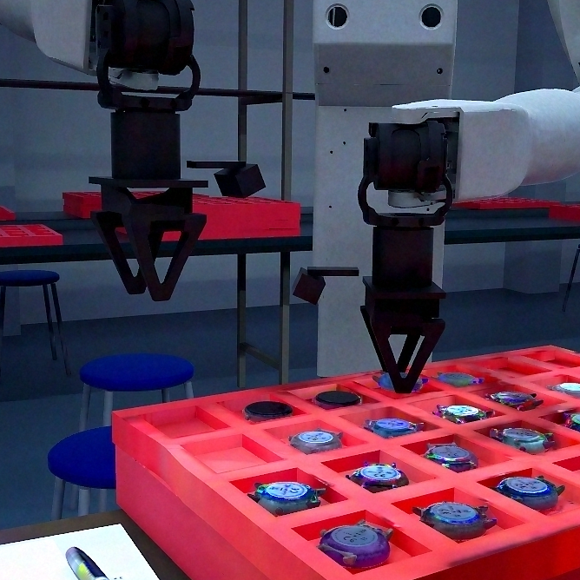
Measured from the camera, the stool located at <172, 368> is 2463 millimetres away.
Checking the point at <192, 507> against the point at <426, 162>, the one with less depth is the point at <192, 507>.
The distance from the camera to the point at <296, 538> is 517 millimetres.
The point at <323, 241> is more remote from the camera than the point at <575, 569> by 694 millimetres.
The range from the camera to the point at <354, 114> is 1201 millimetres.
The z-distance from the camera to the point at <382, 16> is 1118 millimetres.
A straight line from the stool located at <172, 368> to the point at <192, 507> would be 1859 millimetres long.
